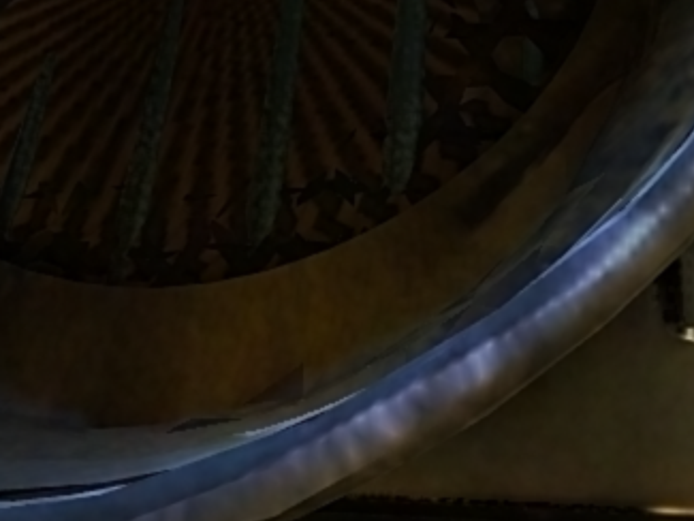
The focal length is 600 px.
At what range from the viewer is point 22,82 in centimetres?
15.4

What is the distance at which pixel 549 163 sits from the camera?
0.359 ft

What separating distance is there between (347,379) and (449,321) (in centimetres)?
2.0

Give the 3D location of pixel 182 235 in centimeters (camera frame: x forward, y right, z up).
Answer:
(13.4, -3.2, 0.7)

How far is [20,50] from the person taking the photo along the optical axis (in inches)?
6.14

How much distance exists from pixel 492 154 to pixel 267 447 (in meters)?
0.072

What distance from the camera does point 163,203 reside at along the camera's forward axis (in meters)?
0.137

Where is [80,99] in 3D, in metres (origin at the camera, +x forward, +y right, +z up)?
(0.149, -0.058, 0.039)

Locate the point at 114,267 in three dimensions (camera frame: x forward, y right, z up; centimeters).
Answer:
(13.7, -4.5, 0.0)

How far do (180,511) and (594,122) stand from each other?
91 millimetres

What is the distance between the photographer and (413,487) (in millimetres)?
113

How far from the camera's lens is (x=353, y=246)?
0.117 m

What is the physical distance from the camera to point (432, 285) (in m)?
0.112

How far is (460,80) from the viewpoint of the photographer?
0.124 m

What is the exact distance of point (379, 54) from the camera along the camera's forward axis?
131 millimetres

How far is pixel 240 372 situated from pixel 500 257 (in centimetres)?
5.1
